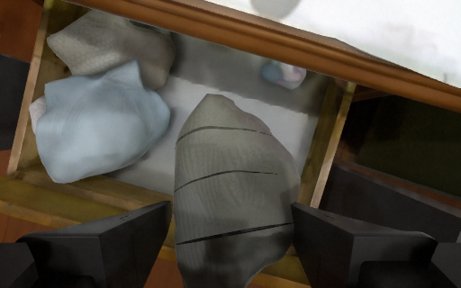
Please estimate the fingertips' distance from the beige-grey textured cloth seen at (101, 46). In centimetres, please. Just the number.
=> 27.6
Camera distance of the large pale blue garment seen at (119, 132), in centimetres? Just the number.
=> 31.7
Give the horizontal offset in the image from the fingertips to the large pale blue garment seen at (119, 132). In centimetres, please. Just the number. Positive means right.
=> -12.8
